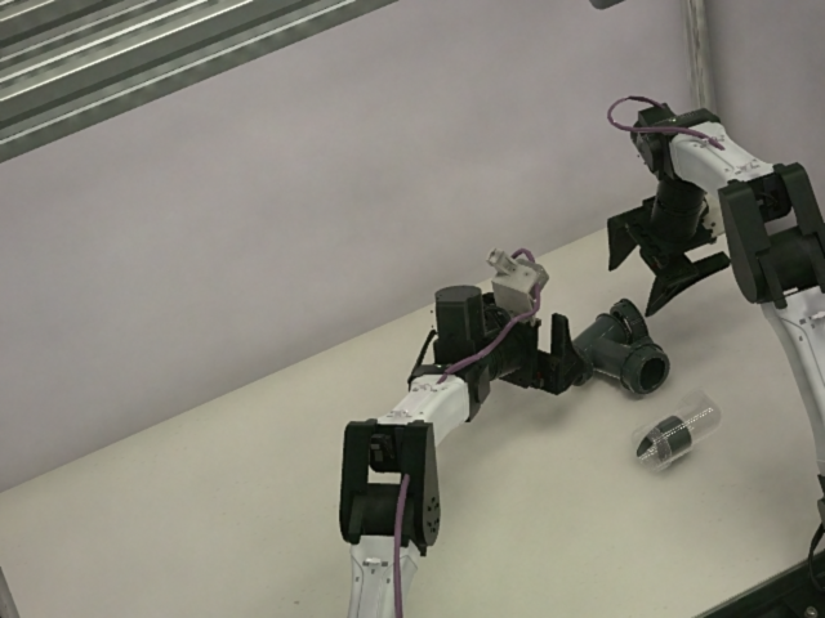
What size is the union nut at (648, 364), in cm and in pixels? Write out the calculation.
Real size: about 6.7 cm
Endpoints: (625, 388), (663, 351)
Size in pixels = sqrt((663 - 625)^2 + (388 - 351)^2) = 53 px
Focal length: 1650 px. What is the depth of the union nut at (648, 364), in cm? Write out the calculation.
Depth = focal length * real size / size in pixels = 1650 * 6.7 / 53 = 208.6 cm
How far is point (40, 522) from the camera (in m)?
2.139
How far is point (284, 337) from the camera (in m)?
2.267
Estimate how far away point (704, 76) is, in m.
2.325
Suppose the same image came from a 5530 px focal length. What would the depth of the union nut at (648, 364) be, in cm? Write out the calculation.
Depth = focal length * real size / size in pixels = 5530 * 6.7 / 53 = 699.1 cm
